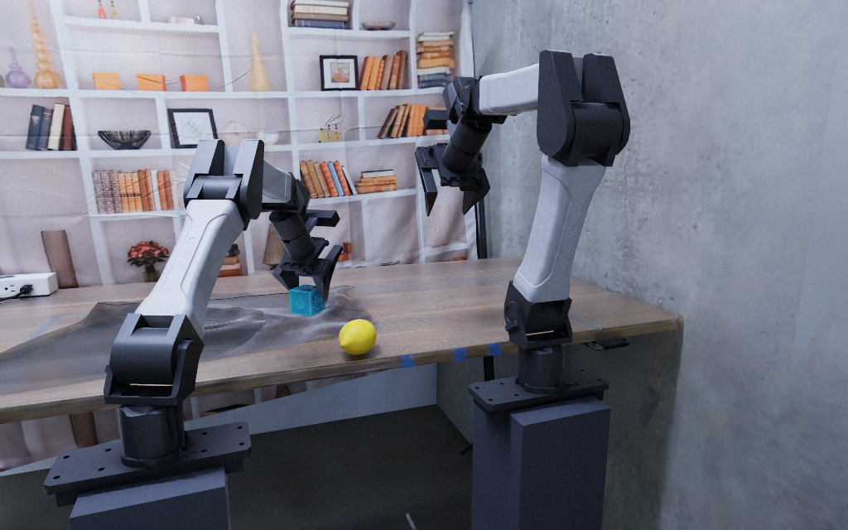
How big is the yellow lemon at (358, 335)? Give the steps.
Physical size: about 6.5 cm
Edges: (344, 350), (371, 323)
Size in the image = sqrt((371 - 344)^2 + (350 - 323)^2) = 38 px
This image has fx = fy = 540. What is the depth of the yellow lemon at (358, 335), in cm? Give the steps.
Distance = focal length * physical size / size in the image = 540 * 6.5 / 38 = 92.4 cm
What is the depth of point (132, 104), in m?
1.33
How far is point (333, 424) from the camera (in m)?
2.45
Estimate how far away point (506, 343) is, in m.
1.00
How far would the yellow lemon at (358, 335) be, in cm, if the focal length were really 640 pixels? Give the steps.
Distance = focal length * physical size / size in the image = 640 * 6.5 / 38 = 109.5 cm
